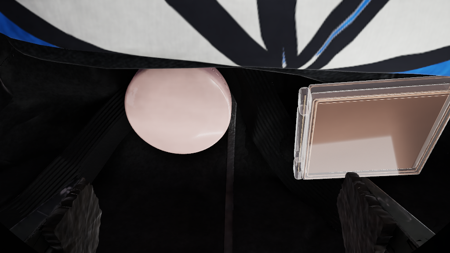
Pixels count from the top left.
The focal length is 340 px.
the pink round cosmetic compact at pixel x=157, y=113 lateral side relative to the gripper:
Left
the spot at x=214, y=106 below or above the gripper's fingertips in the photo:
Above
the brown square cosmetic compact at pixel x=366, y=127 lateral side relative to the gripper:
Right
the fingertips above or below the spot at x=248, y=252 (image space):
Above
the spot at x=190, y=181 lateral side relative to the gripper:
Left
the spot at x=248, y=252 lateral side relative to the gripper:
Right
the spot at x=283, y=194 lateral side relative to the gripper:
Right
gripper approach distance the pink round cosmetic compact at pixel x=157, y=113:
7.5 centimetres
